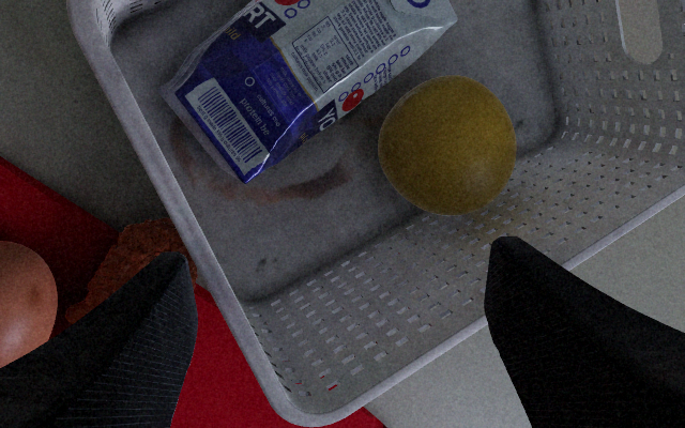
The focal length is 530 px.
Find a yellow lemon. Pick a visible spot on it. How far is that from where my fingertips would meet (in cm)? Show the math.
Where the fingertips would meet: pixel (341, 279), depth ~ 12.7 cm
Yellow lemon: pixel (461, 135), depth ~ 20.4 cm
Forward = object depth - fingertip depth = 20.4 - 12.7 = 7.7 cm
Right of the fingertips ~ 4.6 cm
Down from the fingertips ~ -4.6 cm
Distance = sqrt(forward**2 + right**2 + down**2) = sqrt(7.7**2 + 4.6**2 + (-4.6)**2) = 10.1 cm
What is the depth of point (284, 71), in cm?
17.8
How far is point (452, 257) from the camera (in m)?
0.224
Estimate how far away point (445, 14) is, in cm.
19.7
